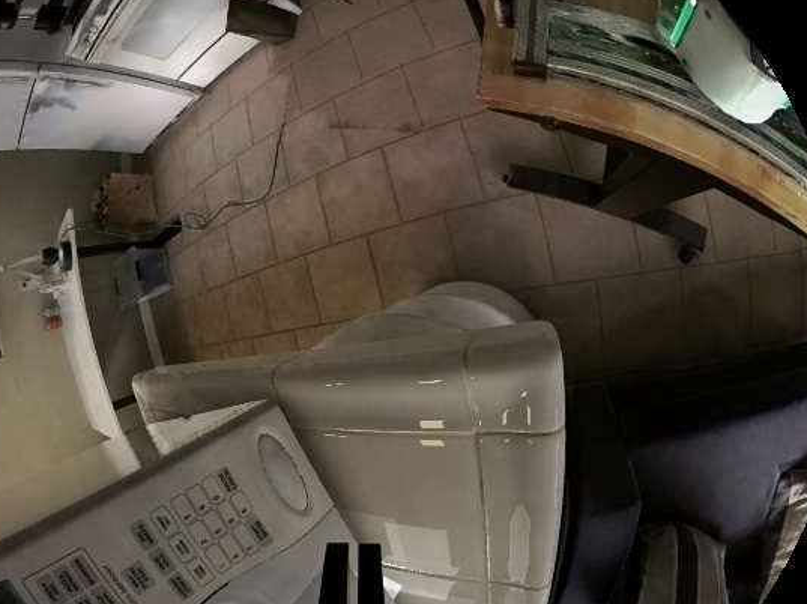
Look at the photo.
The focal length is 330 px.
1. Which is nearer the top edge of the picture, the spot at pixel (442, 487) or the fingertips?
The spot at pixel (442, 487)
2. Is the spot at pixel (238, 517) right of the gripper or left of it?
Left
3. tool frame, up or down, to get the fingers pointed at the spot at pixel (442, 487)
Down
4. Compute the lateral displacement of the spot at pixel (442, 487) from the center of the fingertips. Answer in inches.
Right: 2.3 inches
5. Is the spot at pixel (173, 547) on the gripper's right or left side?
Left
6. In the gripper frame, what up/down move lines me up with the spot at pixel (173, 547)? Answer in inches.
Down: 1.9 inches
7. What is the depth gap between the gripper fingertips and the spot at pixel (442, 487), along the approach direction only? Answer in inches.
About 4.5 inches
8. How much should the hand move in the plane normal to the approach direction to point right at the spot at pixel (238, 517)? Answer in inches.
Left: 2.9 inches and down: 2.1 inches
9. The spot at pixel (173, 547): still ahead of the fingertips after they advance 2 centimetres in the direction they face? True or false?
True
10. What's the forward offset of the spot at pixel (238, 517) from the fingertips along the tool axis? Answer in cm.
About 7.8 centimetres
